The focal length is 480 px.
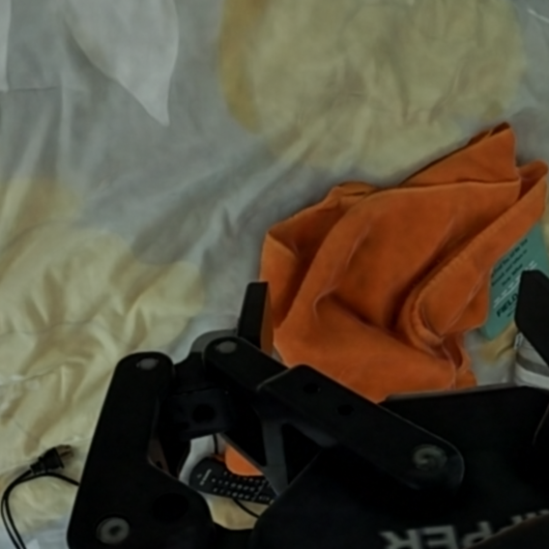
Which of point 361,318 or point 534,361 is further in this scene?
point 534,361

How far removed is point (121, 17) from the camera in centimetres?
32.8

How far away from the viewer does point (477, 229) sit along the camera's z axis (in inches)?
20.91

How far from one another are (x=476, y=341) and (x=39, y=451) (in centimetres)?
62.8

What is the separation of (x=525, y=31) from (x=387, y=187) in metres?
0.297

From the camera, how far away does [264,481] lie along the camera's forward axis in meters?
0.596

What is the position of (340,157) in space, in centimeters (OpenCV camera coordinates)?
(6.6, -12.0, 47.3)

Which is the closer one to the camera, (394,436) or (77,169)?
(394,436)

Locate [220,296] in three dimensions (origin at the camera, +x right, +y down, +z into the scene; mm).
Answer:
(-52, 21, 457)

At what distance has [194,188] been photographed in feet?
1.274

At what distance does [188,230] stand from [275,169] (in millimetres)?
98

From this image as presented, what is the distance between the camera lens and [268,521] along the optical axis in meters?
0.069

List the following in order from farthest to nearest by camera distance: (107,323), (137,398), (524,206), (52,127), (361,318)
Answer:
1. (524,206)
2. (361,318)
3. (107,323)
4. (52,127)
5. (137,398)

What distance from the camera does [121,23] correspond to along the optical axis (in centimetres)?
33.1

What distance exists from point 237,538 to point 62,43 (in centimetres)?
36.0

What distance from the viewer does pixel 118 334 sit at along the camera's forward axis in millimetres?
440

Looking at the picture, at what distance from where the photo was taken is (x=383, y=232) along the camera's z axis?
0.490 m
